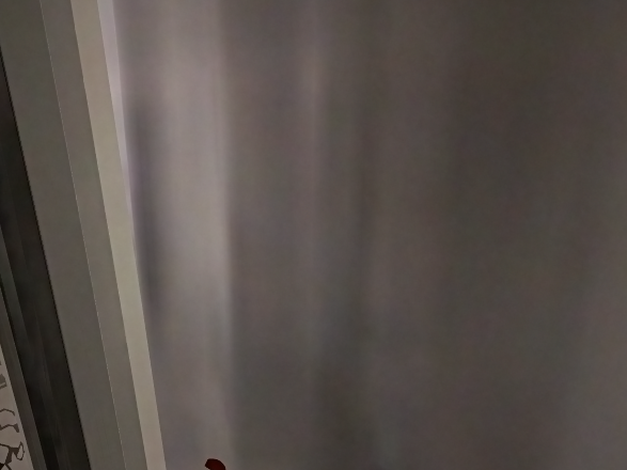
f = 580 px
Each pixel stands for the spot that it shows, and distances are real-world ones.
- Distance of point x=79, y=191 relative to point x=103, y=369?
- Estimated: 14.3 cm.
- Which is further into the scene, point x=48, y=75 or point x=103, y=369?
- The farther one is point x=103, y=369.
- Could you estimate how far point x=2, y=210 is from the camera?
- About 41.2 cm from the camera.
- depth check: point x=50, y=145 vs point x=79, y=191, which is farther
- Point x=79, y=191 is further away.
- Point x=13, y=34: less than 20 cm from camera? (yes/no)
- No
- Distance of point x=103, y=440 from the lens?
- I'd estimate 46.0 cm.
